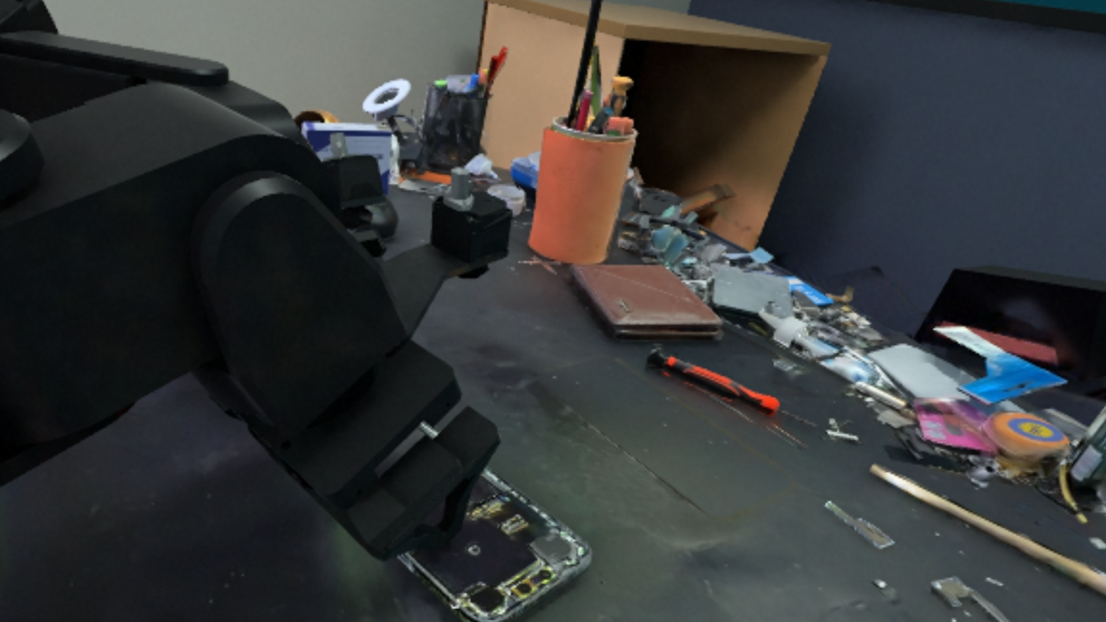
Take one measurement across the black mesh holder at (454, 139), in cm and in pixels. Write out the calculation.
Physical span ≈ 8.7 cm
Opposite edges: (422, 126), (489, 135)
Apparent span = √((489 - 422)² + (135 - 126)²) = 68 px
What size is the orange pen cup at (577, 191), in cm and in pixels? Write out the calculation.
Physical span ≈ 12.2 cm
Opposite edges: (563, 262), (590, 134)
Apparent span = √((590 - 563)² + (262 - 134)²) = 131 px
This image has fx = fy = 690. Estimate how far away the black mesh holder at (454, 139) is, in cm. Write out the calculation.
Distance from the camera = focal length · physical span / apparent span = 690 · 8.7 / 68 = 88.3 cm
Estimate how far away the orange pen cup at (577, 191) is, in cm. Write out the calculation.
Distance from the camera = focal length · physical span / apparent span = 690 · 12.2 / 131 = 64.3 cm
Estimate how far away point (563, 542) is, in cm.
34.3
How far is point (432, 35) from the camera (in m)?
1.765
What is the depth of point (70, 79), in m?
0.431
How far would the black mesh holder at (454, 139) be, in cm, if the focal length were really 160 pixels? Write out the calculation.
Distance from the camera = focal length · physical span / apparent span = 160 · 8.7 / 68 = 20.5 cm
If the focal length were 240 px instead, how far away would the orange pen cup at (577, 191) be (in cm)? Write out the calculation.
Distance from the camera = focal length · physical span / apparent span = 240 · 12.2 / 131 = 22.4 cm
